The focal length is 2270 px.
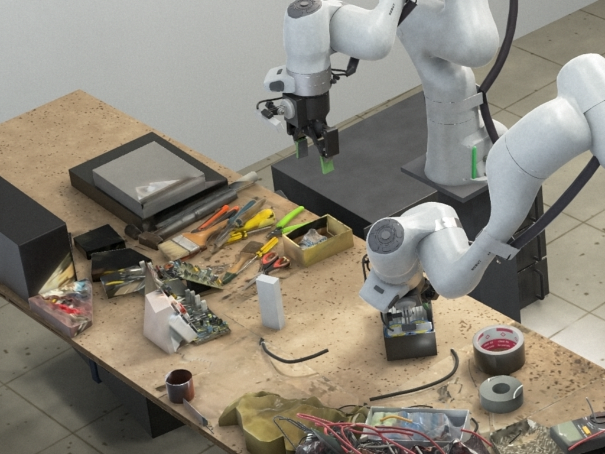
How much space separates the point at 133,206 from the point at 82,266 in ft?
0.578

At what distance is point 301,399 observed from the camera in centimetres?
419.6

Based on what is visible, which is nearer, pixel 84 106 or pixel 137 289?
pixel 137 289

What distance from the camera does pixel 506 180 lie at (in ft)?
13.097

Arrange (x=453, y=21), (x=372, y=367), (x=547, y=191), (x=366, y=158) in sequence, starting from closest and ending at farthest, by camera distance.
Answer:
1. (x=372, y=367)
2. (x=453, y=21)
3. (x=366, y=158)
4. (x=547, y=191)

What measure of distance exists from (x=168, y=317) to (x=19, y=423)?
134.6 centimetres

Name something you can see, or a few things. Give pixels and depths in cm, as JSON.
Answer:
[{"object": "light grey block", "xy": [269, 292], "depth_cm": 444.0}, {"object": "green handled wire cutters", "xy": [292, 214], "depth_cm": 482.7}, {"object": "open gold box", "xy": [332, 230], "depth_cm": 475.4}, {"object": "tape roll", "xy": [513, 337], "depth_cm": 431.6}]

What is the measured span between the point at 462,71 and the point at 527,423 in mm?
937

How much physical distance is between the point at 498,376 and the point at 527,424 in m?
0.137

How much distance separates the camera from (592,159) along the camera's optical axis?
397.8 centimetres

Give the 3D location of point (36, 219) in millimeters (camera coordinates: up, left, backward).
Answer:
(15, 544, -4652)

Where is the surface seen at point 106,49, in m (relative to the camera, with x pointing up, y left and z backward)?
(0.478, 0.529, -6.132)

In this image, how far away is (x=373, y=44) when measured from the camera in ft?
14.315

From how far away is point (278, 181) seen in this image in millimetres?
5659

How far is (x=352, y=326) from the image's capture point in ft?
14.649

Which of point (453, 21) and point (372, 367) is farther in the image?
point (453, 21)

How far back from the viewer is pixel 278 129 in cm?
440.1

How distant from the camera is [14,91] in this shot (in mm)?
6002
